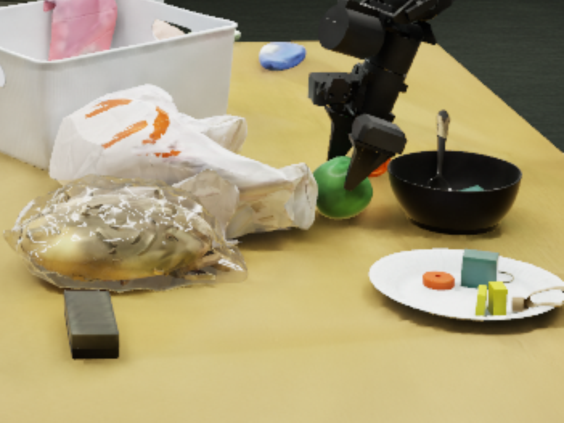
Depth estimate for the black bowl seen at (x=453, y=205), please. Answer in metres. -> 2.41 meters
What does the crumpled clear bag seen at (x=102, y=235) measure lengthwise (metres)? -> 0.25 meters
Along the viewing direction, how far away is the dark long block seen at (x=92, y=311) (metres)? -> 2.09 meters
